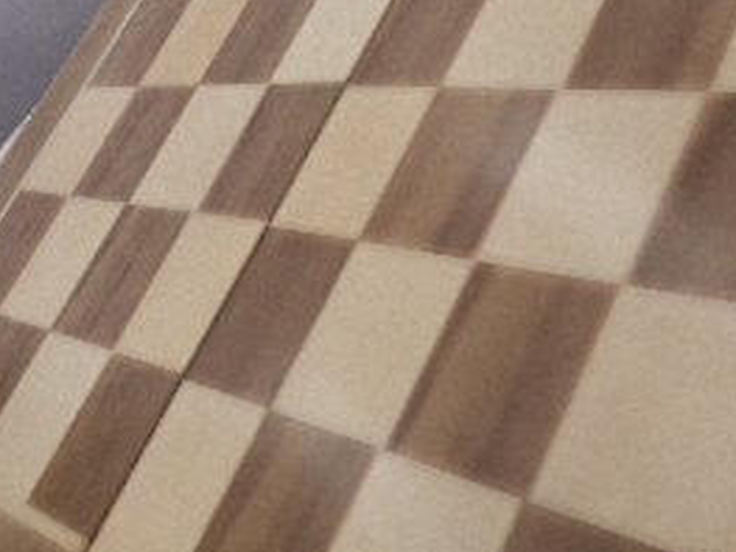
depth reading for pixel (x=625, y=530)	6.0 in
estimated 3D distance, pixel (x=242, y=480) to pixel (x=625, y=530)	2.9 in
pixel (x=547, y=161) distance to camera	7.7 in
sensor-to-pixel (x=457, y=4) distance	9.2 in
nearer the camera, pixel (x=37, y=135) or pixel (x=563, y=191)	Pixel (x=563, y=191)
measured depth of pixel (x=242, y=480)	8.2 in
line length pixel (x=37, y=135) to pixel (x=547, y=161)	7.6 in
